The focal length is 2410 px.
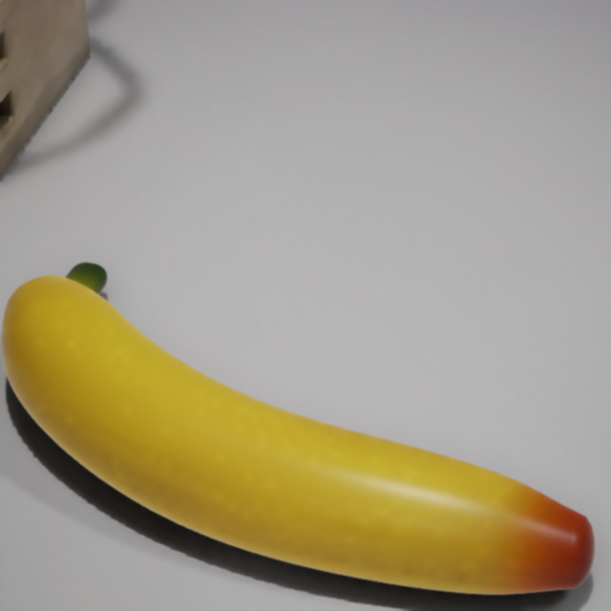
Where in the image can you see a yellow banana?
(504, 529)

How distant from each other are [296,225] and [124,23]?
13.8cm

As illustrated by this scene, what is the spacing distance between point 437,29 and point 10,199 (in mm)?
163

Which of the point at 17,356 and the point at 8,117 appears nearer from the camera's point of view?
the point at 17,356

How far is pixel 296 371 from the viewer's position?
2.094 feet

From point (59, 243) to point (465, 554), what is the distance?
7.67 inches

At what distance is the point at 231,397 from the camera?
1.887 ft

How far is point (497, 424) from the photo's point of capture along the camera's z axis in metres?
0.617

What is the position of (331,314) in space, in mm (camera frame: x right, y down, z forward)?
(7, 2, 659)

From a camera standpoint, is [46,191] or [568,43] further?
[568,43]

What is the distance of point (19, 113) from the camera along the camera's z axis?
72.8 cm

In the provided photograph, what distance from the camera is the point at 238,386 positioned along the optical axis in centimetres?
63.4

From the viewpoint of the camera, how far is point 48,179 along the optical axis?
2.367 ft

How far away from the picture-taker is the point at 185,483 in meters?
0.566

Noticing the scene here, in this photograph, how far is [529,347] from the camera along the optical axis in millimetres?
644

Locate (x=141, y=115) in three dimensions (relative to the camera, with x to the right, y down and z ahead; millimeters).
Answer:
(-51, -59, 750)

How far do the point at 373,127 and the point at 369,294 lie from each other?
9.0cm

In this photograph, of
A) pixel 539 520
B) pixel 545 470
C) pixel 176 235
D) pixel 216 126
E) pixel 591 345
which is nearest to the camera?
pixel 539 520
